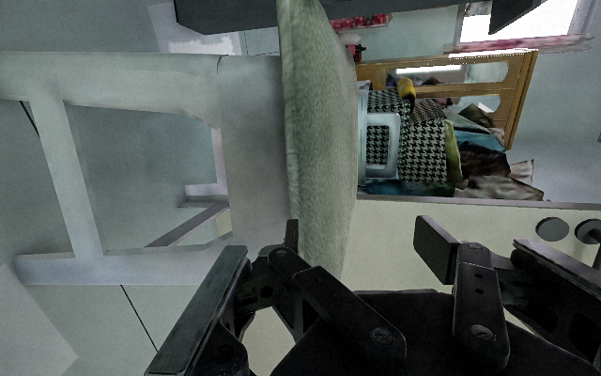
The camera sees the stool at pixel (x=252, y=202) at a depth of 0.295 m.
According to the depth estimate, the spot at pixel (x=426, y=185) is 1.142 m from the camera.
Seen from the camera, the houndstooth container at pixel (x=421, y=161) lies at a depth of 1.090 m.
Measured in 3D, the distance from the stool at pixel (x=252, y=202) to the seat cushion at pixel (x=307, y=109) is 0.125 m.
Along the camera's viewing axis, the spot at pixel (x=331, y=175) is 0.266 m out.
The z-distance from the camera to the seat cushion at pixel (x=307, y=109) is 0.216 m.
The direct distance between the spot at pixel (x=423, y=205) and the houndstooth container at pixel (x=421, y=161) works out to 0.472 m.
